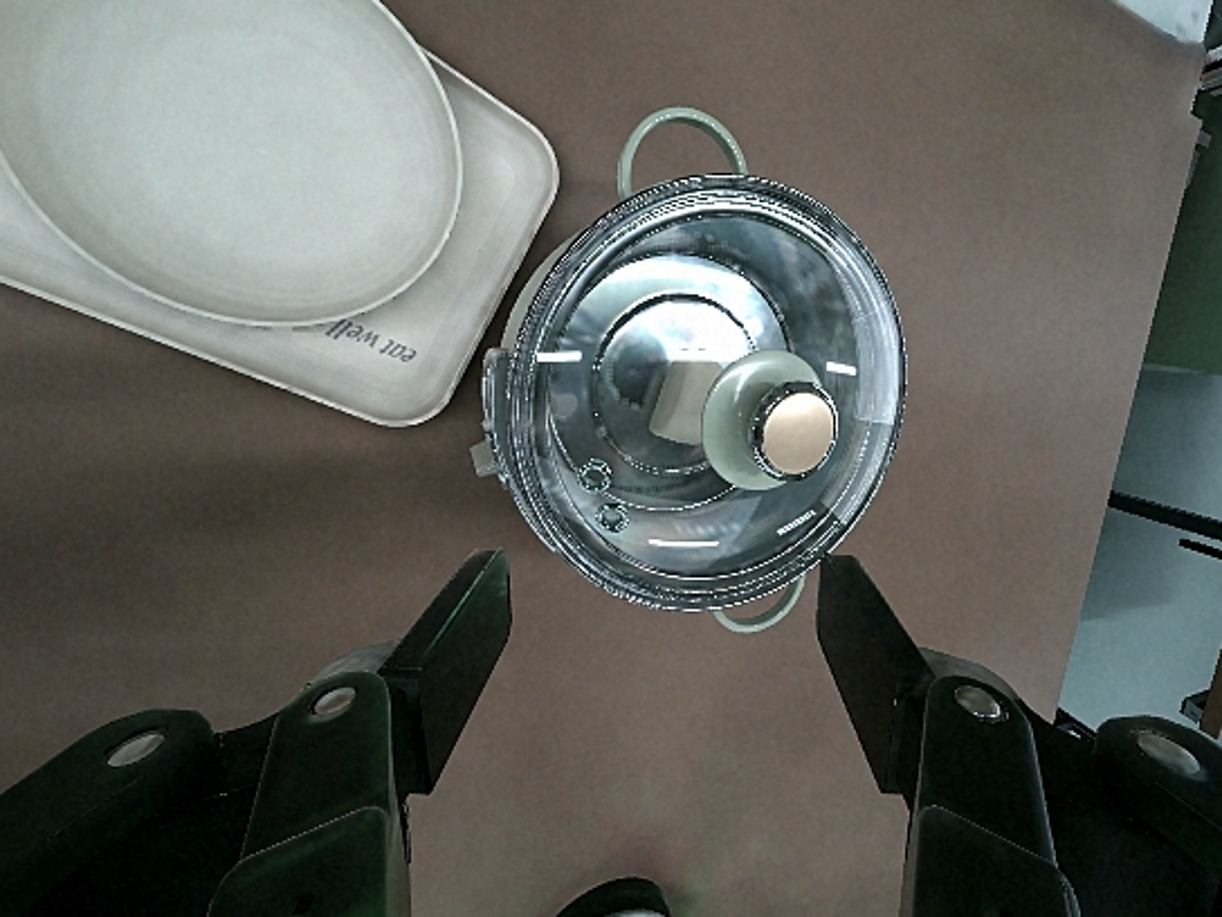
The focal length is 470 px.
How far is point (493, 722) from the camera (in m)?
0.381
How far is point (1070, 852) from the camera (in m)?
0.055
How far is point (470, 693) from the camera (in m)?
0.087
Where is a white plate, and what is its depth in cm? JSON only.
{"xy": [333, 160], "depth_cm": 27.7}
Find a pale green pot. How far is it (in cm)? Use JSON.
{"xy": [502, 392], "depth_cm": 23.2}
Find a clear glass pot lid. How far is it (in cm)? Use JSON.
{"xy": [769, 367], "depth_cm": 22.4}
